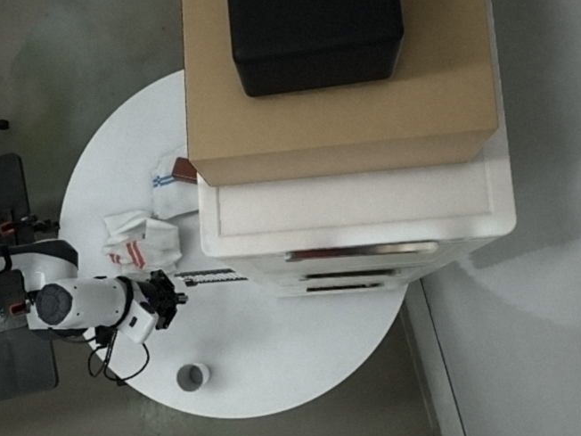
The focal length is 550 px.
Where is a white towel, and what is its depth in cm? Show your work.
Pixel: (126, 242)
Opposite edges: (100, 249), (178, 241)
Size in pixels = √((178 - 100)² + (249 - 241)²) = 78 px
Actual size ≈ 18.7 cm
Distance = focal length · actual size / size in pixels = 550 · 18.7 / 78 = 131.9 cm
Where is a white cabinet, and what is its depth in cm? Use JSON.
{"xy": [336, 256], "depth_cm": 54.4}
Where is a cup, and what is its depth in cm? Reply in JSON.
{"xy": [191, 382], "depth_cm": 136.5}
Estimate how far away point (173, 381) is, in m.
1.389
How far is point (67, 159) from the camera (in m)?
2.322
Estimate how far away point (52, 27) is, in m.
2.399
